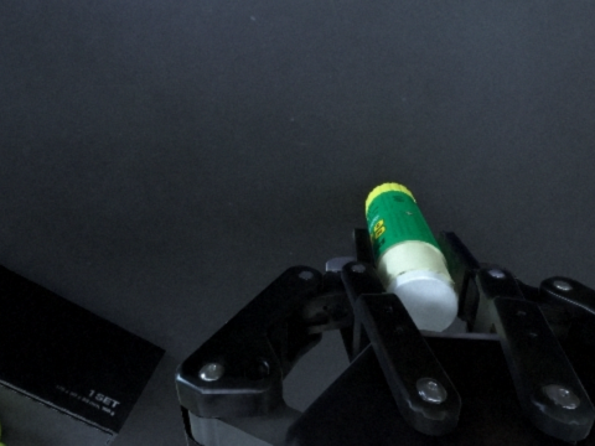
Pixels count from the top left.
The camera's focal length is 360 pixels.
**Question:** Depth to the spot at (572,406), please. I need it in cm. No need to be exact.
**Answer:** 7 centimetres

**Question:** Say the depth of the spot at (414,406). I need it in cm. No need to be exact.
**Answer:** 7 centimetres

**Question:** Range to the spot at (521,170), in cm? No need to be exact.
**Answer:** 23 centimetres

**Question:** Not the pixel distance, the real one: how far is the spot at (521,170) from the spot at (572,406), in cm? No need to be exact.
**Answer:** 20 centimetres

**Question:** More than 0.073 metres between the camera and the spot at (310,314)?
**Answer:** Yes

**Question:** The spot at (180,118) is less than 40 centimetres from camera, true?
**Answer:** Yes

